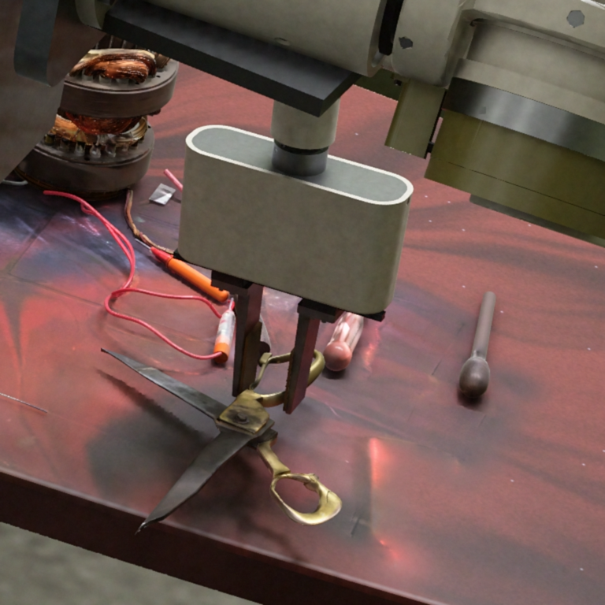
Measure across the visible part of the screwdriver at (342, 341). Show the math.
Actual size ≈ 1.8 cm
Edges: (332, 337), (355, 346)
Size in pixels = √((355 - 332)² + (346 - 337)²) = 25 px
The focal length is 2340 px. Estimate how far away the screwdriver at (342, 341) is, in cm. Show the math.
Distance = focal length · actual size / size in pixels = 2340 · 1.8 / 25 = 168.5 cm
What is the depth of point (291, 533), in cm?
152.5
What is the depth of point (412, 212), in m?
1.92
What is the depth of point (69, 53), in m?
1.01
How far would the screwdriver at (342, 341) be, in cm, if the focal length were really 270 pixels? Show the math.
Distance = focal length · actual size / size in pixels = 270 · 1.8 / 25 = 19.4 cm
